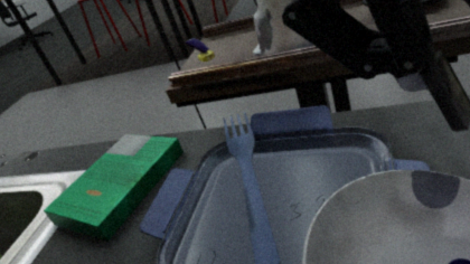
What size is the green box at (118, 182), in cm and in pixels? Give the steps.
True span: about 13.1 cm
Endpoints: (71, 230), (164, 137)
Span in pixels = sqrt((164 - 71)^2 + (230 - 137)^2) = 132 px
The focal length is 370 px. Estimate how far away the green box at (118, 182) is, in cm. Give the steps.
Distance = focal length * true span / span in pixels = 370 * 13.1 / 132 = 36.7 cm
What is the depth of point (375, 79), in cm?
202.9
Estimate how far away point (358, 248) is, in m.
0.211
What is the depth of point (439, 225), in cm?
21.6
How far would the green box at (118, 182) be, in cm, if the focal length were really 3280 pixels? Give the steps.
Distance = focal length * true span / span in pixels = 3280 * 13.1 / 132 = 325.5 cm
